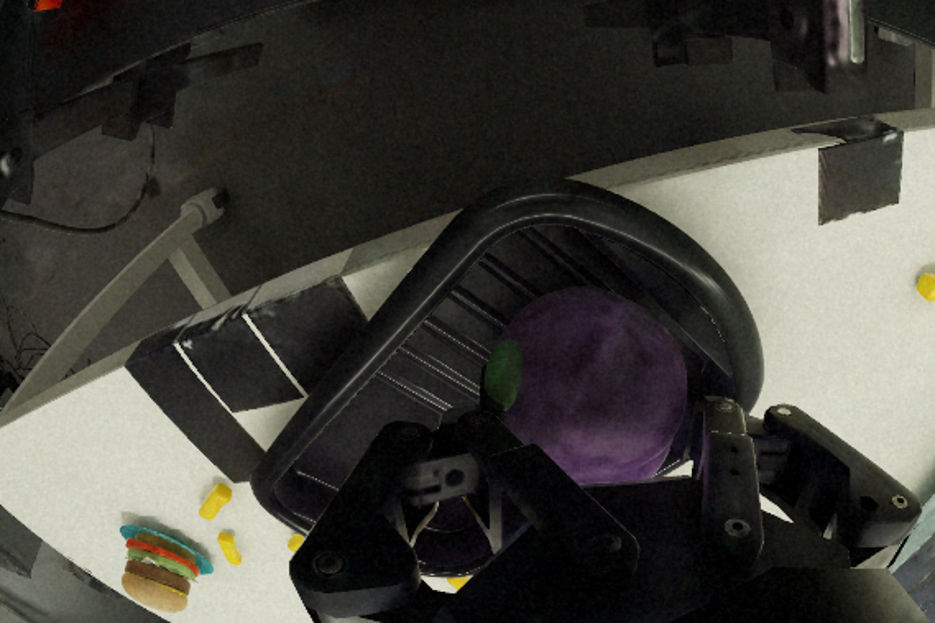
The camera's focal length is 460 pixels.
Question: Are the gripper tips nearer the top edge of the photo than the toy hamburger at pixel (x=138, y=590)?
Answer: Yes.

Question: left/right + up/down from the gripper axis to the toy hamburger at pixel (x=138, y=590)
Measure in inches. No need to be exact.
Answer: 13 in to the left and 9 in down.

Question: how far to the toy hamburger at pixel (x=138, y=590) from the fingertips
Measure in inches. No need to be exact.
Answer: 16 in.

